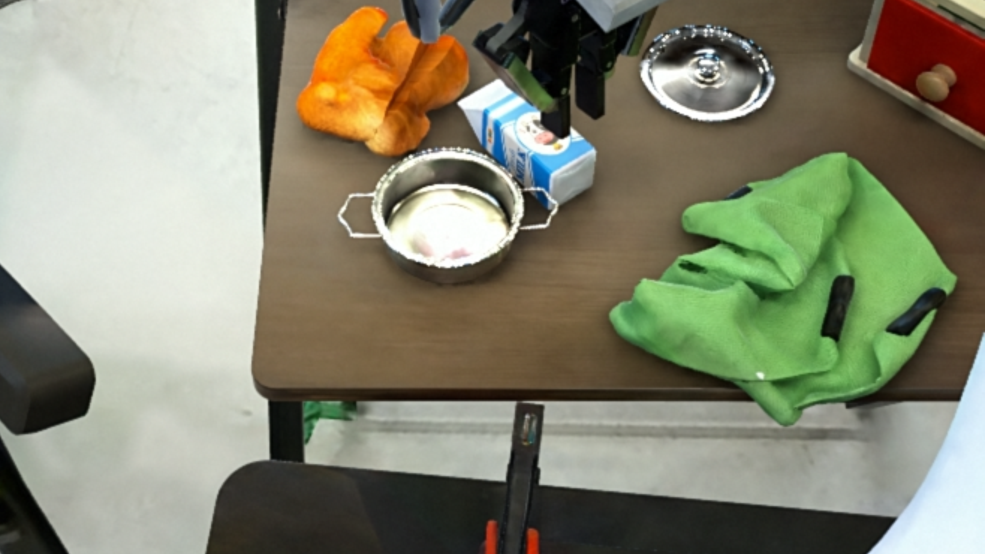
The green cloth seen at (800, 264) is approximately 6.7 inches in width.
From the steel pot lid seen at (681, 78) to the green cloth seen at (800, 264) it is 7.9 inches.
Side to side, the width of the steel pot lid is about 3.9 inches.
